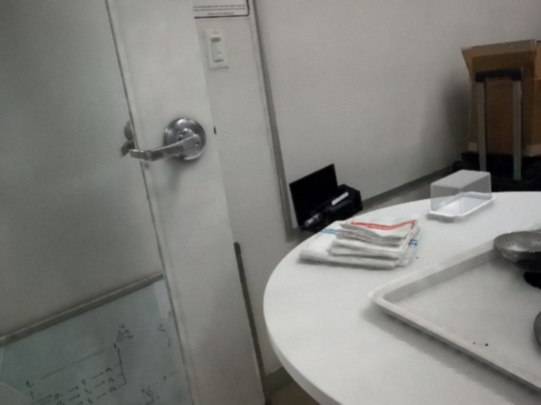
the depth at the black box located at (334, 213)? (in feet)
About 5.4 feet

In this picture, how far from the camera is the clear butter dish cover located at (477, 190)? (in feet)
About 3.8 feet

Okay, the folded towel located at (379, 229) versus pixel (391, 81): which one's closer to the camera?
The folded towel located at (379, 229)

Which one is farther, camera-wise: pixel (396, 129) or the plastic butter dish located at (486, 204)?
Pixel (396, 129)

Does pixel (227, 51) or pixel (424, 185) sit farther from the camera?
Pixel (424, 185)

